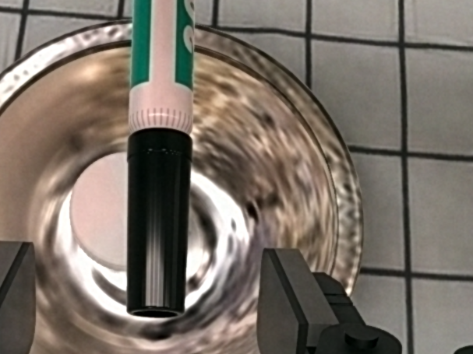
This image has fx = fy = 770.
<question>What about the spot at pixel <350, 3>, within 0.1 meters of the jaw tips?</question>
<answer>No.</answer>
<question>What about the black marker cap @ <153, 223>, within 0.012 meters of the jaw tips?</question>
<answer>No.</answer>
